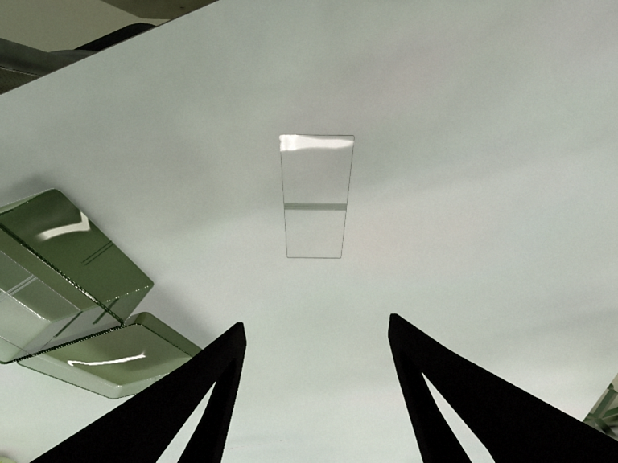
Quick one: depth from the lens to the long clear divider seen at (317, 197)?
17.9 centimeters
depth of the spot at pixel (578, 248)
20.9 centimeters
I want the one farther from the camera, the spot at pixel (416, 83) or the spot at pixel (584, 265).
the spot at pixel (584, 265)
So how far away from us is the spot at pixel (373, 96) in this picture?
14.9 centimeters
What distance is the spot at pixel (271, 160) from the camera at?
17.0 centimeters
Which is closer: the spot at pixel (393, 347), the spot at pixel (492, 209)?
the spot at pixel (393, 347)
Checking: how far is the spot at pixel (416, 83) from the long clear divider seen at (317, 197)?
9.6 centimeters
